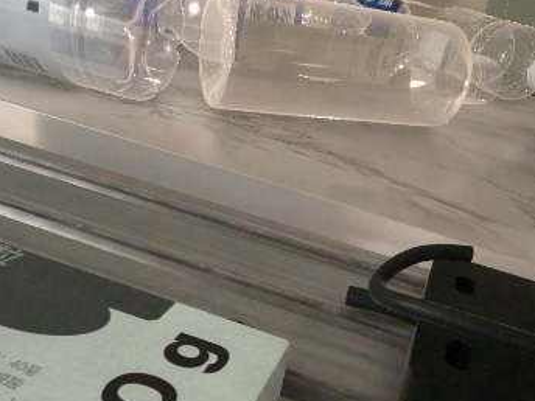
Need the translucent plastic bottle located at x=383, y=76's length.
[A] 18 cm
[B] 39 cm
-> A
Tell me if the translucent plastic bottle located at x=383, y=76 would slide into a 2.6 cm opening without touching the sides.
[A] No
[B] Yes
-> A
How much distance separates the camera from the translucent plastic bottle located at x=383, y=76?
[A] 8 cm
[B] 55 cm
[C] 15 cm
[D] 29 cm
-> D
